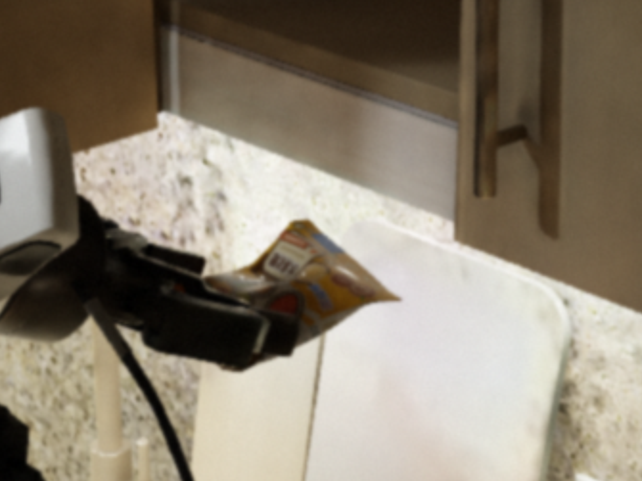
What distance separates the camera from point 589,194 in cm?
122.0

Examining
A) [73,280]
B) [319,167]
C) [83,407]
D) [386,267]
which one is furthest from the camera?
[83,407]

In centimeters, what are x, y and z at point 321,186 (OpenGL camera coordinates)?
(0.0, 4.2, -185.9)

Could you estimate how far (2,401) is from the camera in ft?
7.573

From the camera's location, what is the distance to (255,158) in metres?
1.911

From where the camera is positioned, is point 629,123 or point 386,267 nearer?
point 629,123

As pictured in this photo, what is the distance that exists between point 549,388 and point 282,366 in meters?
0.300

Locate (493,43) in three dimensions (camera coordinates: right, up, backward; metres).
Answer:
(0.087, 0.100, -1.202)

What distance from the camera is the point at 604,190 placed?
121.1 cm

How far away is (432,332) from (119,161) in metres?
0.400

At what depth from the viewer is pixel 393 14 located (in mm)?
1442

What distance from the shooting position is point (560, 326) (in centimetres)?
168.3

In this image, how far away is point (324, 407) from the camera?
1.876 m

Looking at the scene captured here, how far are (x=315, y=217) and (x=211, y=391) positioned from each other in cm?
20.8

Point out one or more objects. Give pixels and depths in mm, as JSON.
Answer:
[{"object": "cutting board", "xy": [441, 426], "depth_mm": 1782}]

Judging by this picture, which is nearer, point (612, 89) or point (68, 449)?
point (612, 89)

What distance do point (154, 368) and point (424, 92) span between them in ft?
2.709

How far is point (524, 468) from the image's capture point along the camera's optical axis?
1.725 m
